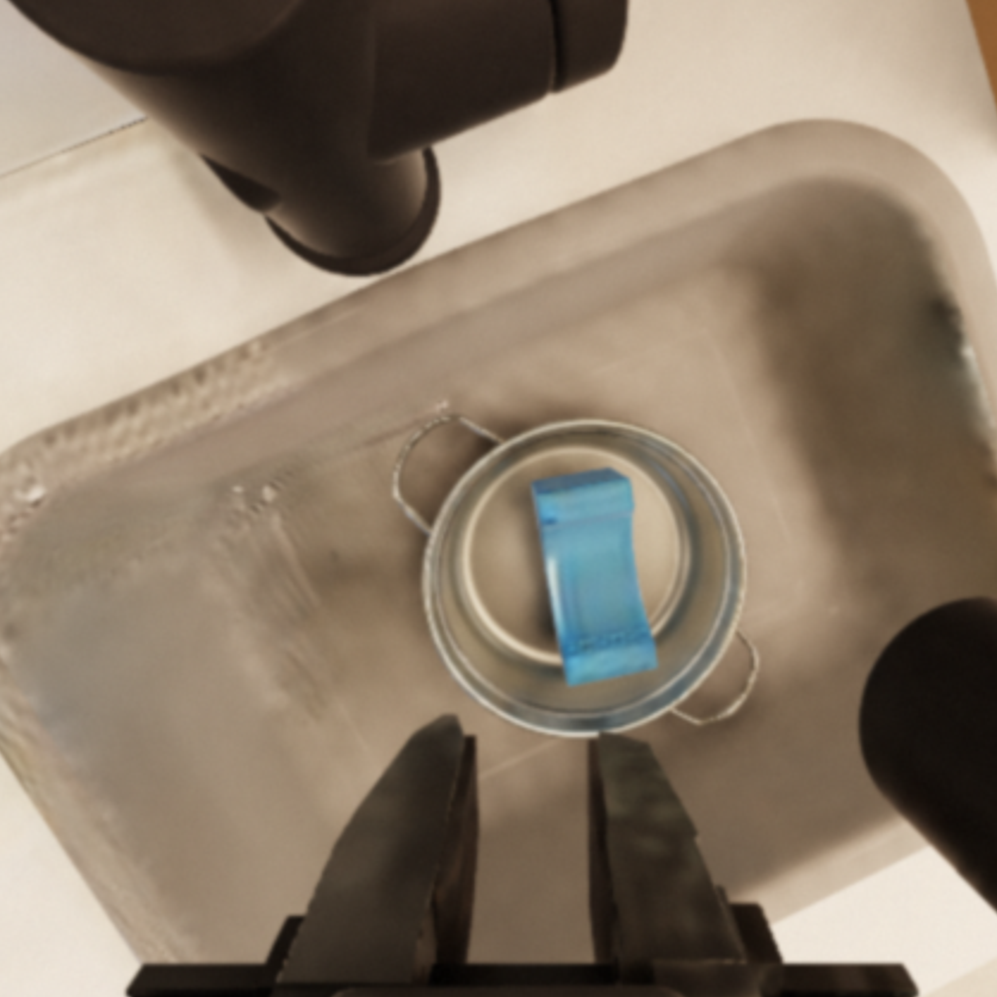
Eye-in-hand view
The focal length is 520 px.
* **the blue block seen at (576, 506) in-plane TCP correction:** Right by 12 mm; up by 42 mm.
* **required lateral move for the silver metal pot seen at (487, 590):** Left.
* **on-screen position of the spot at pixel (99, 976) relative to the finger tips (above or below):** Below.
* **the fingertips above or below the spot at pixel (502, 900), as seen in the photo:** Above.
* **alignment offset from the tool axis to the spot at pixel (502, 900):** Left by 10 mm; down by 72 mm.
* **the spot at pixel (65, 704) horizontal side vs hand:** Left.
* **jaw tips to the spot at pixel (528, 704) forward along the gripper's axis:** 56 mm.
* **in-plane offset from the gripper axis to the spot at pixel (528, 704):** Left by 3 mm; down by 23 mm.
